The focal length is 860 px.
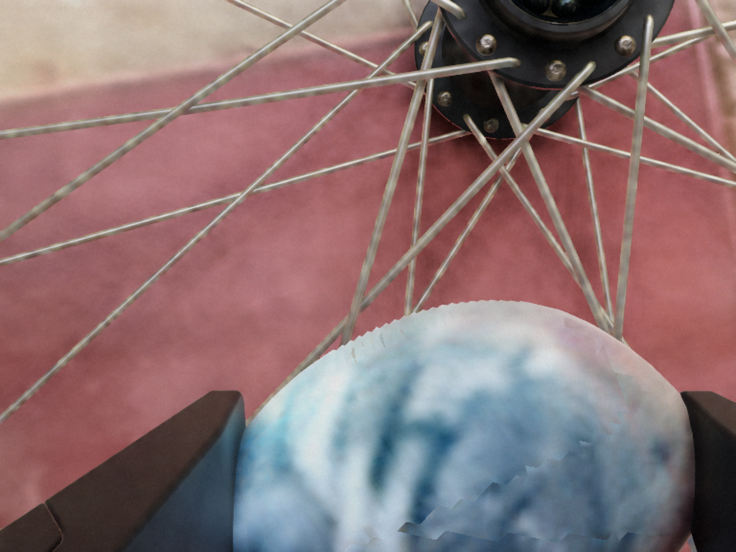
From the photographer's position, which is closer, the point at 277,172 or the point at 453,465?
the point at 453,465

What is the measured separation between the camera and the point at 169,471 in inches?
3.31

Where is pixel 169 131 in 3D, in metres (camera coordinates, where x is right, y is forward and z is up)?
(-0.051, 0.223, 0.037)

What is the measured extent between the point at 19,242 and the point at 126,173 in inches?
1.29

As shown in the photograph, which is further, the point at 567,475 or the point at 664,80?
the point at 664,80

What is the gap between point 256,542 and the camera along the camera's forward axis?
3.98 inches

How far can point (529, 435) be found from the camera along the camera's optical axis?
9.8 cm

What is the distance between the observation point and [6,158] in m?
0.223

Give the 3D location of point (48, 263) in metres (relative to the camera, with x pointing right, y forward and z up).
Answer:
(-0.082, 0.222, 0.003)

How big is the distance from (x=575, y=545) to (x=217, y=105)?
0.335 feet

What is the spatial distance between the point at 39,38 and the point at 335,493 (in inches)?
6.79

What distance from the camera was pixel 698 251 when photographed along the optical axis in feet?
0.725

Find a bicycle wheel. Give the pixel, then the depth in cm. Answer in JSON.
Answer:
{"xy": [478, 53], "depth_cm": 15.3}

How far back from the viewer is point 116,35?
0.224 metres

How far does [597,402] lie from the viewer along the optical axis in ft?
0.326

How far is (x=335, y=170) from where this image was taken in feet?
0.693

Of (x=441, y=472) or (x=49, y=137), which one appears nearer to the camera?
(x=441, y=472)

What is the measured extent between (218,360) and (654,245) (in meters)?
0.116
